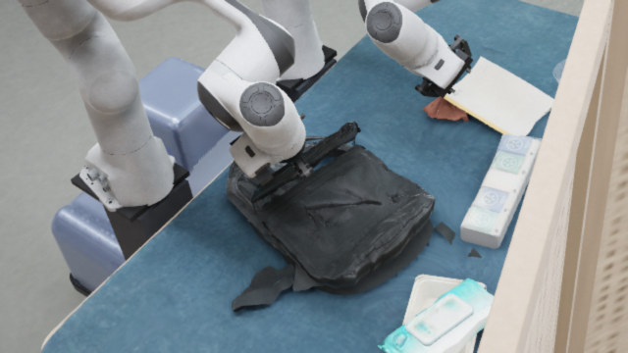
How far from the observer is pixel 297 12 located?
6.760 ft

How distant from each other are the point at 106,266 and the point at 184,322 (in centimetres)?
70.5

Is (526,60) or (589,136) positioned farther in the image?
(526,60)

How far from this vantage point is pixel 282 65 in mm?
1482

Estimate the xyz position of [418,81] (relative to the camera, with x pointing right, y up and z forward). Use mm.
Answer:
(242, 219, 2122)

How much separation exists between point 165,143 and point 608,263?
4.588 ft

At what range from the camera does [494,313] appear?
46.1 centimetres

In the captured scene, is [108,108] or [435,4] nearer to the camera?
[108,108]

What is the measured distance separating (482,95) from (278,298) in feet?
2.209

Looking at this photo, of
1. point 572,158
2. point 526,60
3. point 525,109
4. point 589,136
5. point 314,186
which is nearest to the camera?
point 572,158

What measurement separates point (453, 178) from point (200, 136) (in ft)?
2.056

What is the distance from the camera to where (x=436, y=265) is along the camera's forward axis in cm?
173.1

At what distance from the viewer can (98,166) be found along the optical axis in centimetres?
191.6

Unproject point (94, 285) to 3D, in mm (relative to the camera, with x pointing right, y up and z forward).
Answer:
(-601, -300, 2511)

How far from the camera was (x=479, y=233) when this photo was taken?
1.732 metres

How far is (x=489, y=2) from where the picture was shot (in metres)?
2.311

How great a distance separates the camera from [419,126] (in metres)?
2.011
